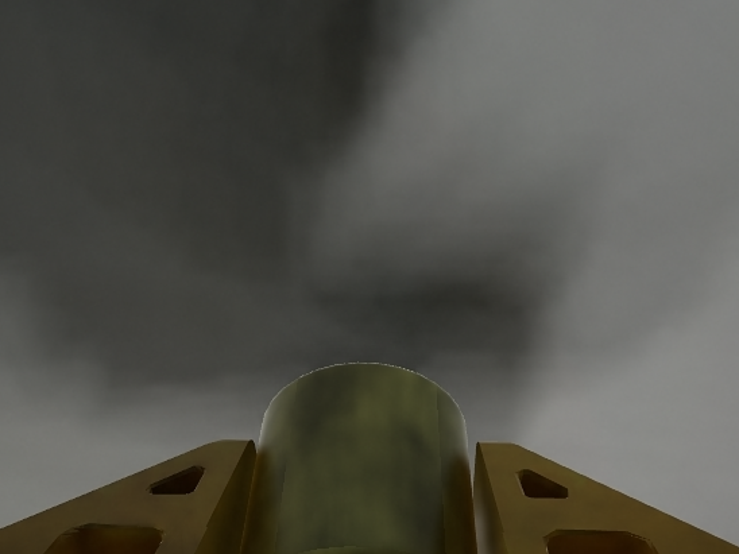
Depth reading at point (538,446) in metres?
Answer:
0.151 m
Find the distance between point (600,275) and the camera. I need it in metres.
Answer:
0.123 m
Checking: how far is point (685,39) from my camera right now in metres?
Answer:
0.098 m
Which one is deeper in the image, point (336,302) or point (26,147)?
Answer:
point (336,302)
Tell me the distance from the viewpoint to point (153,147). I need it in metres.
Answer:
0.104 m
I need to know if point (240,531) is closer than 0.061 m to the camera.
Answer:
no
